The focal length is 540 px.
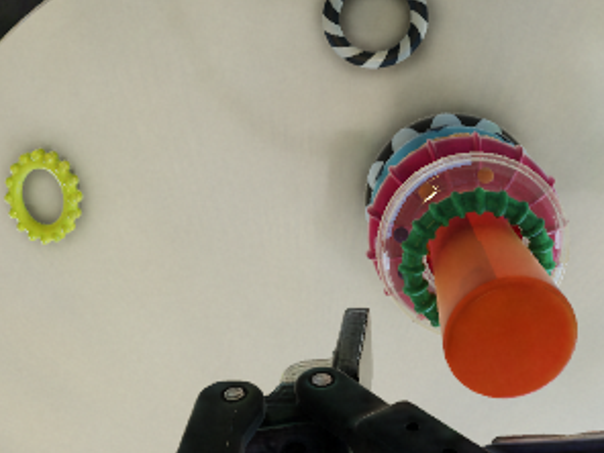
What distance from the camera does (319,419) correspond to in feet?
0.342

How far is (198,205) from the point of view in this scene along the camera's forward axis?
14.03 inches

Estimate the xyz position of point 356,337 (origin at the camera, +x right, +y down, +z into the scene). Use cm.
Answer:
(1.3, 2.8, 13.3)

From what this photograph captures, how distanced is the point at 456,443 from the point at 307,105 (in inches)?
10.60

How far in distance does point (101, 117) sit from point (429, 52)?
0.708 feet

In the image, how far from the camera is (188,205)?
358 millimetres

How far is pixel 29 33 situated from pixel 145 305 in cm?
21.4

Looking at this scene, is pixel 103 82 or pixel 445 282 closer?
pixel 445 282

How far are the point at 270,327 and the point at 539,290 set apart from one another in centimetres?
25.7

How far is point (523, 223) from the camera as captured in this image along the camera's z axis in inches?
7.62

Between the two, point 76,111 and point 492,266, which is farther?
point 76,111

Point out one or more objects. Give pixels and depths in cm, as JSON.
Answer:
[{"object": "yellow green ring", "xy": [72, 196], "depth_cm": 35.8}, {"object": "orange rod", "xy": [531, 341], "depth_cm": 14.2}]

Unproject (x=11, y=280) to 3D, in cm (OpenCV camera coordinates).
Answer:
(-24.0, 3.6, 40.3)

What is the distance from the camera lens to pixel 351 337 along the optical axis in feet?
0.438

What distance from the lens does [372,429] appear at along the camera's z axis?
0.088 meters

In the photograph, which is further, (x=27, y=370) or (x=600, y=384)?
(x=27, y=370)

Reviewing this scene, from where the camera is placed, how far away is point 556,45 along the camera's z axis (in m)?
0.287

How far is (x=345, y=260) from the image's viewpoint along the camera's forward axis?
1.148 ft
